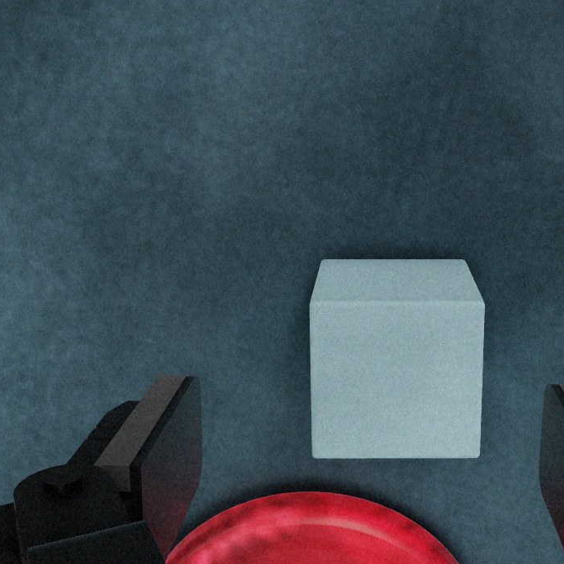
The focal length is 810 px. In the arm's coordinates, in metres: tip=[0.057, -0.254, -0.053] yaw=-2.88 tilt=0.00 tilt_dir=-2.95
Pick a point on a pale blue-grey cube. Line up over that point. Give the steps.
Pale blue-grey cube: pixel (415, 402)
Going straight down, the gripper lands at: (372, 390)
Gap right in the picture ≈ 0.010 m
Gap up in the picture ≈ -0.003 m
Picture right, in the arm's axes = (cos(yaw), sin(yaw)) = (cos(-2.88), sin(-2.88)) = (-0.966, -0.259)
Picture up, in the arm's axes = (-sin(yaw), cos(yaw)) = (0.259, -0.966)
Move = gap right · picture right + gap up · picture up = 0.010 · (-0.966, -0.259) + (-0.003) · (0.259, -0.966) = (-0.010, 0.000) m
Goal = tip + move = (0.057, -0.254) + (-0.010, 0.000) = (0.047, -0.254) m
Length of the move = √((-0.010)² + 0.000²) = 0.010 m
Lined up before moving (within 0.02 m)? 0.010 < 0.02, so yes
